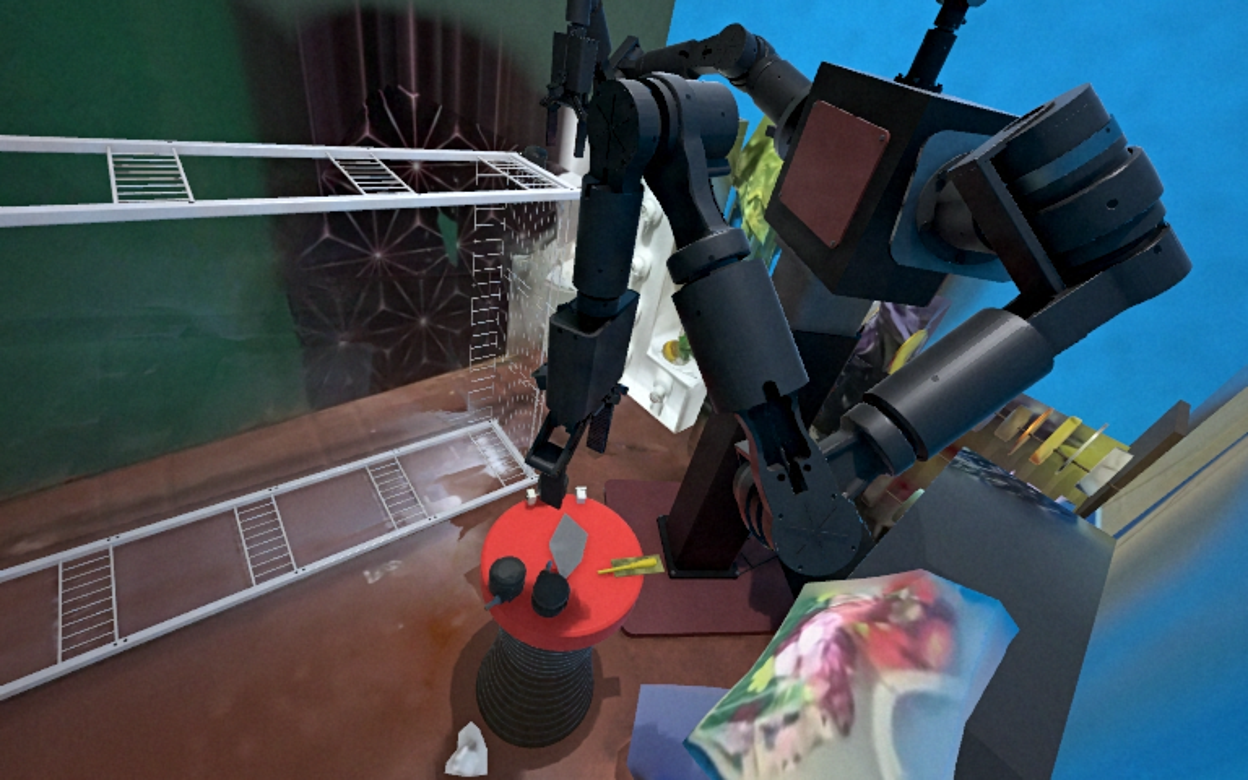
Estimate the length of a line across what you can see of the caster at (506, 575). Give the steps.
Actual size ~ 6.3 cm
Endpoints: (503, 602), (509, 555)
Apparent size = sqrt((509 - 503)**2 + (602 - 555)**2) = 47 px
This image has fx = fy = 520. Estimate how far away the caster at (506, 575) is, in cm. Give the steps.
Distance from the camera = focal length * actual size / apparent size = 520 * 6.3 / 47 = 69.7 cm
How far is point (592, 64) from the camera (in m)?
1.033
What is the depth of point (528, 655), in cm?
83.3
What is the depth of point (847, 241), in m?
0.741
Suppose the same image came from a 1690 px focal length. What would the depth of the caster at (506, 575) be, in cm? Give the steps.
Distance from the camera = focal length * actual size / apparent size = 1690 * 6.3 / 47 = 226.5 cm
